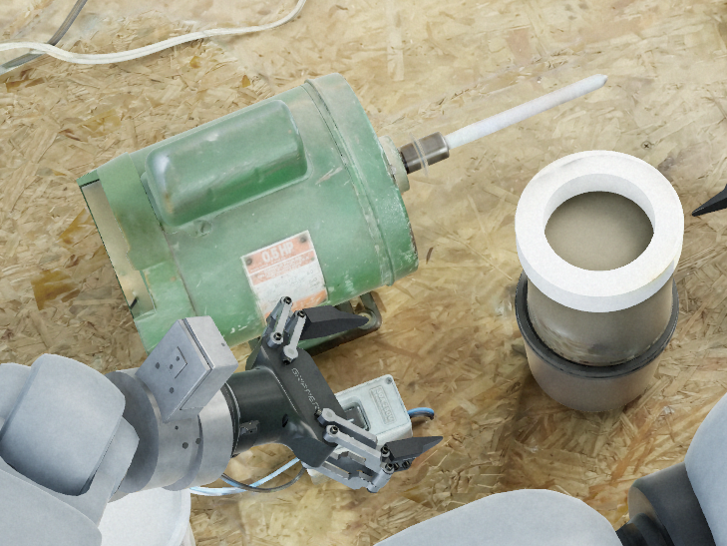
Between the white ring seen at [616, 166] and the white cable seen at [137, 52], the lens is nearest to the white ring.
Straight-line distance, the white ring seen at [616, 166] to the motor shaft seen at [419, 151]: 0.6ft.
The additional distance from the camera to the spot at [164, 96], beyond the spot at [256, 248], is 0.8ft.
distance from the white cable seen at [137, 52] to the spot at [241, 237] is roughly 1.0ft
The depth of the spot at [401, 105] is 5.5ft.
